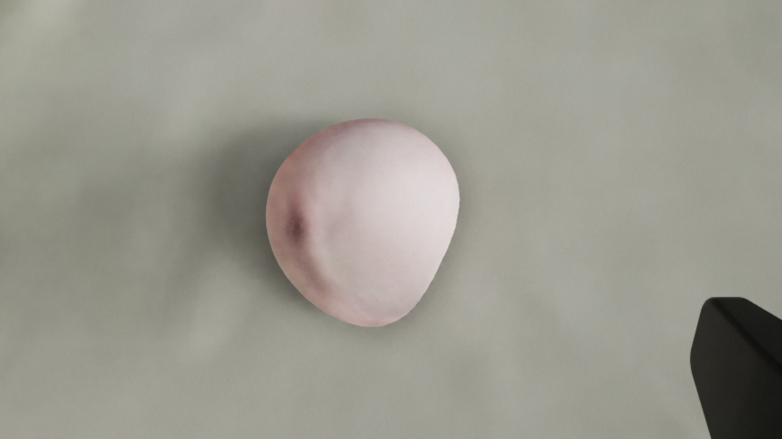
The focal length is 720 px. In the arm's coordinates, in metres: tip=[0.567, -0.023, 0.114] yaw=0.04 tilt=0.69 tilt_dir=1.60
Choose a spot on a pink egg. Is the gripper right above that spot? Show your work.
Pink egg: pixel (385, 181)
Spot straight below the gripper: (373, 337)
Gap right in the image ~ 0.005 m
Gap up in the image ~ 0.047 m
Image right, in the arm's axes = (cos(yaw), sin(yaw)) = (cos(0.04), sin(0.04)) = (0.999, 0.040)
Image up, in the arm's axes = (-sin(yaw), cos(yaw)) = (-0.040, 0.999)
Move = gap right * image right + gap up * image up = 0.005 * (0.999, 0.040) + 0.047 * (-0.040, 0.999) = (0.003, 0.047) m
Goal = tip + move = (0.567, -0.023) + (0.003, 0.047) = (0.570, 0.024) m
Length of the move = sqrt(0.003**2 + 0.047**2) = 0.047 m
Lined up (within 0.02 m)? 0.047 >= 0.02, so no
